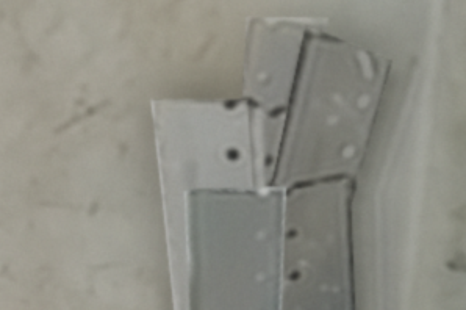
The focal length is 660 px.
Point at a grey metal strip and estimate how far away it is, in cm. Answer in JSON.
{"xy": [233, 219], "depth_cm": 9.8}
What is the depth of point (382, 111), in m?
0.096
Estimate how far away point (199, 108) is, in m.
0.092
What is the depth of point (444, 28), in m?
0.089
